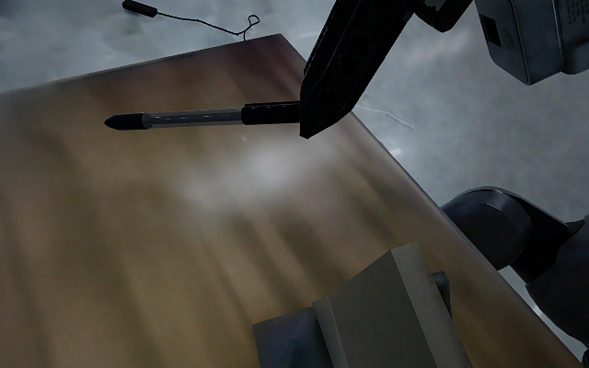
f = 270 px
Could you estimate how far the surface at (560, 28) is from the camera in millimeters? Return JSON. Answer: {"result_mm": 101}
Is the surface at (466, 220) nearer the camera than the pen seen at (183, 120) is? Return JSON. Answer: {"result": false}
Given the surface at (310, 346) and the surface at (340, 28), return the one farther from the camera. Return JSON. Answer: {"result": "surface at (310, 346)"}
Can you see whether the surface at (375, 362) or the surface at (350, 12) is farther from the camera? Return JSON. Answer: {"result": "surface at (350, 12)"}
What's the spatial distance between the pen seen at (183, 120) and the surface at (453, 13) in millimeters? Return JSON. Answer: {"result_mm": 143}
